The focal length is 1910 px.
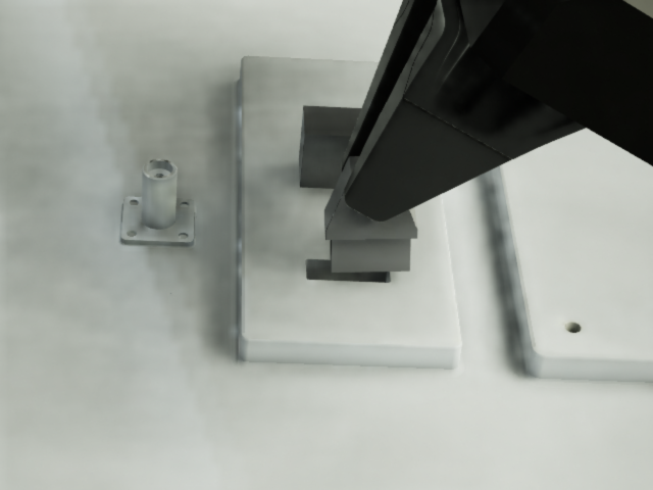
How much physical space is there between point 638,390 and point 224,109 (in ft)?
0.463

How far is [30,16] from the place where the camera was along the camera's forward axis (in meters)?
0.537

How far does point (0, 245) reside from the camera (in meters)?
0.456

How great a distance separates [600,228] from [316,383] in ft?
0.285

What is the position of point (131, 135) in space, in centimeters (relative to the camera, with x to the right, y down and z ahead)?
(-5.1, -2.8, 49.6)

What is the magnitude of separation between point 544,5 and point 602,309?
0.477ft

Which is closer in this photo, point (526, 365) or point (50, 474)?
point (50, 474)

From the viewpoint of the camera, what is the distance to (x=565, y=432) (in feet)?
1.377

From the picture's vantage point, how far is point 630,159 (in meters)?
0.490

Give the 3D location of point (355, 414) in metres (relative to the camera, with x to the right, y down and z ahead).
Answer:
(0.006, 0.037, 0.419)

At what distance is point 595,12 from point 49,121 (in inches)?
8.71

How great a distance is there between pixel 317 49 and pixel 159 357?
0.453 feet

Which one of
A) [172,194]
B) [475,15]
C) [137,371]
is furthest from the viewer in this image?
[172,194]

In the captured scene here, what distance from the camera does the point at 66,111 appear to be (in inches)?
19.75

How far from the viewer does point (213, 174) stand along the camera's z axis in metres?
0.485

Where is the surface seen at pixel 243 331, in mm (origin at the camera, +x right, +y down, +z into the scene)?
(-18, 19, 426)

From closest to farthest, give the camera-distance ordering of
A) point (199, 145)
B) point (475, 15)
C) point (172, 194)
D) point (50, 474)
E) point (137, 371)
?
1. point (475, 15)
2. point (50, 474)
3. point (137, 371)
4. point (172, 194)
5. point (199, 145)

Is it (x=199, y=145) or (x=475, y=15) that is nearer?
(x=475, y=15)

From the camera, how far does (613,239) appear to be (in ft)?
1.519

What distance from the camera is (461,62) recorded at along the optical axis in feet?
1.300

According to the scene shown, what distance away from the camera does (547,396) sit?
429 mm

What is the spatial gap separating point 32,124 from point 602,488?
18.2 centimetres
